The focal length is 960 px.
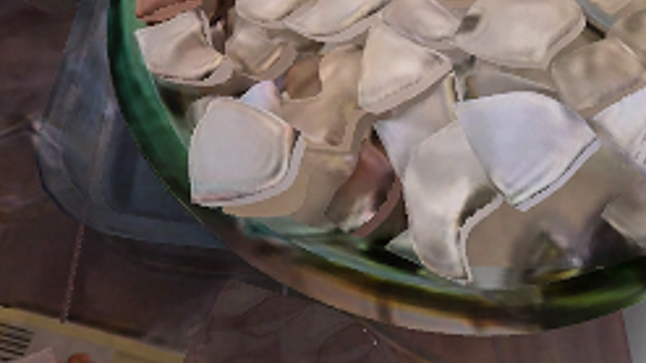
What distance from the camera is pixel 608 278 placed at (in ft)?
0.99

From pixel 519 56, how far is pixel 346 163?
6.7 centimetres

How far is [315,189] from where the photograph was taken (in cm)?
30.9

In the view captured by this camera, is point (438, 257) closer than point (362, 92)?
Yes

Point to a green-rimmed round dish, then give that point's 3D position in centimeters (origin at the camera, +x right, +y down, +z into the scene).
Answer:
[351,252], at (0.9, 2.2, 30.3)

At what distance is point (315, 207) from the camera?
30.7 cm

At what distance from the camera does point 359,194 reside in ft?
0.94

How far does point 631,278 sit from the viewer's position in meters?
0.30

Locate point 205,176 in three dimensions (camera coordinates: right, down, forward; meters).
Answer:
(-0.033, -0.002, 0.279)

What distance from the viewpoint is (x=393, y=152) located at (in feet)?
0.94

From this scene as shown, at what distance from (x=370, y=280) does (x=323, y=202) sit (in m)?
0.03

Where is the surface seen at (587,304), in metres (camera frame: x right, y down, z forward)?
(0.083, 0.039, 0.298)

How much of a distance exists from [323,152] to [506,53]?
0.232 feet

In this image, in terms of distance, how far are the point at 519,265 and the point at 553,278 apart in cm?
1.2

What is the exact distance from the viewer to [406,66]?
28.4cm

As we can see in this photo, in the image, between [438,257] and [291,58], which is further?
[291,58]

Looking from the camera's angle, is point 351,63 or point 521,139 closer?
point 521,139

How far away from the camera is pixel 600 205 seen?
302 mm
